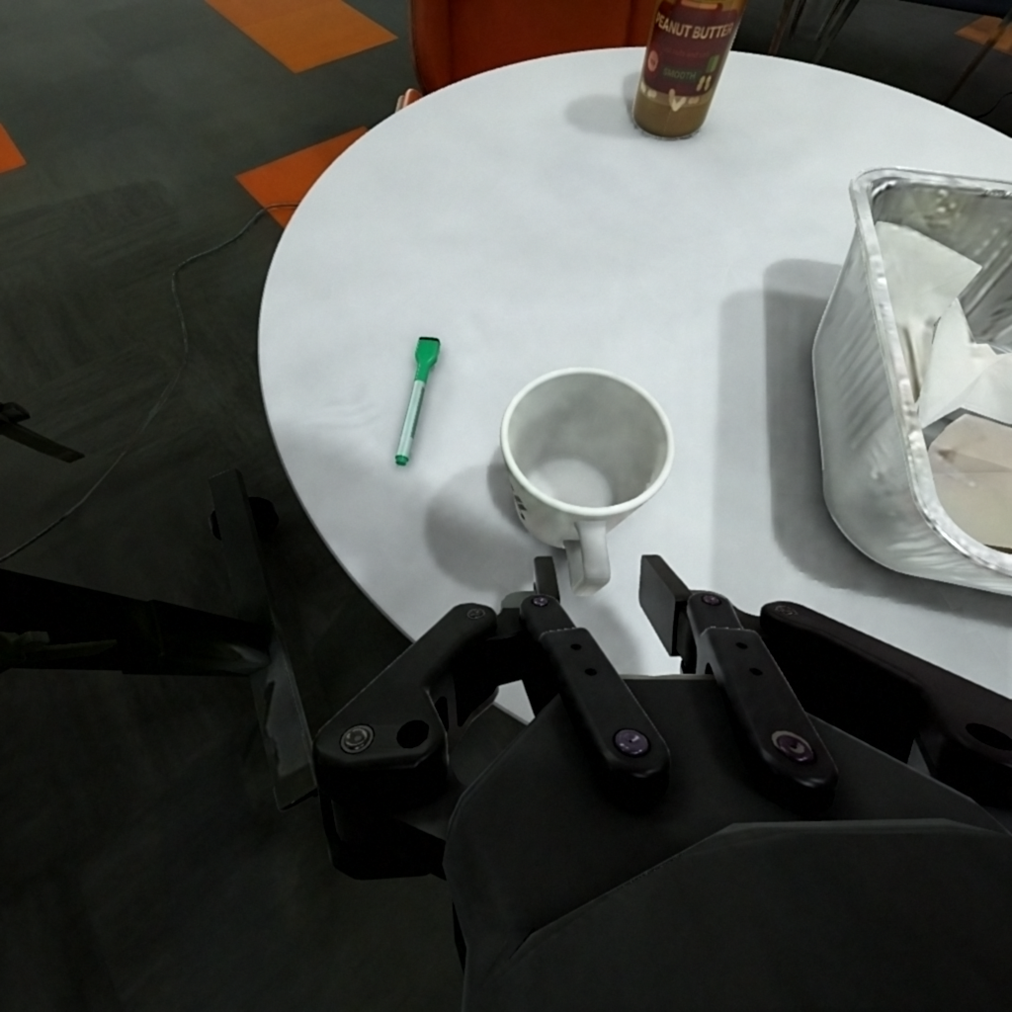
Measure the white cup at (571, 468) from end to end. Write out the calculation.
True size ≈ 11.1 cm
Edges: (534, 535), (624, 377)
Apparent size = √((624 − 534)² + (535 − 377)²) = 182 px
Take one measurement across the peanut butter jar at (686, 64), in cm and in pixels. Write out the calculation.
True size ≈ 8.7 cm
Edges: (644, 55), (722, 73)
Apparent size = √((722 − 644)² + (73 − 55)²) = 80 px
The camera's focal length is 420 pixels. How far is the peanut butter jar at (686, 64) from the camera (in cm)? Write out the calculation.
Depth = focal length × true size / apparent size = 420 × 8.7 / 80 = 45.7 cm
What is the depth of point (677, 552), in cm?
29.5
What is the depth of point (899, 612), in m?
0.279
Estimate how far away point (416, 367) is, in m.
0.360
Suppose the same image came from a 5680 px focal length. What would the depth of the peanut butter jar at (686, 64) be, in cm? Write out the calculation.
Depth = focal length × true size / apparent size = 5680 × 8.7 / 80 = 617.7 cm
